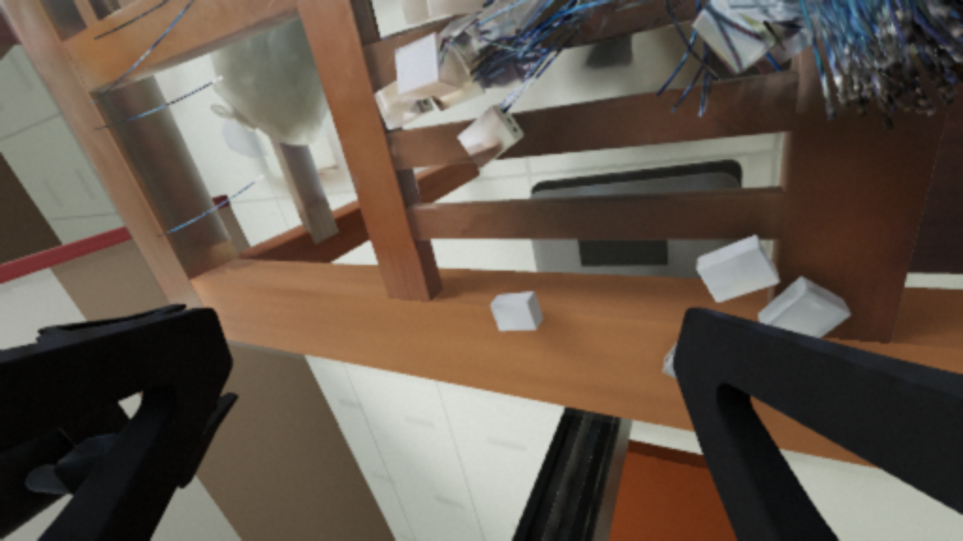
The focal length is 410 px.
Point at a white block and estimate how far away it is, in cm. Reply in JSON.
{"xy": [523, 312], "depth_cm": 30.4}
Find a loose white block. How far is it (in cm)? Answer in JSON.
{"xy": [482, 138], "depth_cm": 25.7}
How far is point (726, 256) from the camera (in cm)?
22.6
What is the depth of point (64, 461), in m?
0.21
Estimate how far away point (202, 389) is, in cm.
7.4
